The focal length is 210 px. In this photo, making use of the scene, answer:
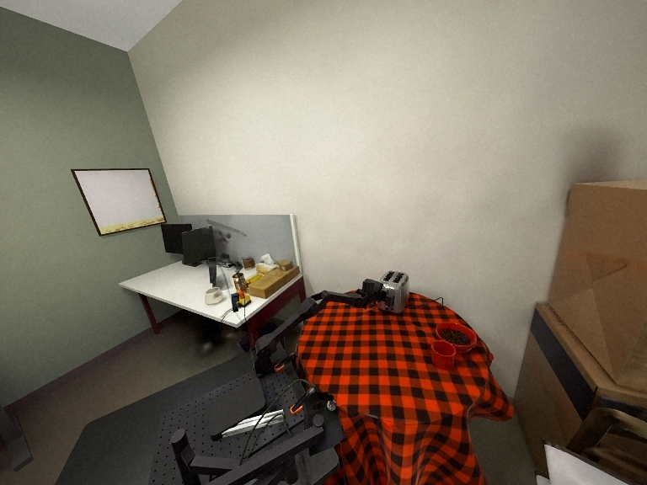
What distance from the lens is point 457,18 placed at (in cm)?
102.1

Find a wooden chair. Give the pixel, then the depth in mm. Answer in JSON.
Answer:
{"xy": [637, 465], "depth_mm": 640}

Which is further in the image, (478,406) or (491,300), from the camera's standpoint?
(491,300)

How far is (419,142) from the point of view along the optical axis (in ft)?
4.094

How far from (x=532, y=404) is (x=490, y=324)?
42.5 centimetres

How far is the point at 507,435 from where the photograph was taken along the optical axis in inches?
49.08

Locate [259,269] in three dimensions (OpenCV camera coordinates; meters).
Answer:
(-0.630, 0.271, 2.083)

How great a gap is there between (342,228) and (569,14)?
1.441 meters

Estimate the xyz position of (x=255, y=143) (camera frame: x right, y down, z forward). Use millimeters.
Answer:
(-586, -855, 1817)

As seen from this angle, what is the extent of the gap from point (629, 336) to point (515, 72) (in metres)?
1.149

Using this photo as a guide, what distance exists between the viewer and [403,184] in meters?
1.361

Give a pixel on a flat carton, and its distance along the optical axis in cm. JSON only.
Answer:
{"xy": [260, 285], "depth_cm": 166.7}

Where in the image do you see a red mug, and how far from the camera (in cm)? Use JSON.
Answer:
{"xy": [446, 359], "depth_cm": 86.4}

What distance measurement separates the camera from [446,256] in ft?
4.484

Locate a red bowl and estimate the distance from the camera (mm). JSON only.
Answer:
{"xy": [456, 327], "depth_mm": 1043}

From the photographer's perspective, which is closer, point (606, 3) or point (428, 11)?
point (606, 3)

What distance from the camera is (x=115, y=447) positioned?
0.710m

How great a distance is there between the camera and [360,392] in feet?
2.730

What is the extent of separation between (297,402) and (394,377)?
1.339 ft

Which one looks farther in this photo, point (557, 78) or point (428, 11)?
point (428, 11)

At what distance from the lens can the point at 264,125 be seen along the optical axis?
67.72 inches
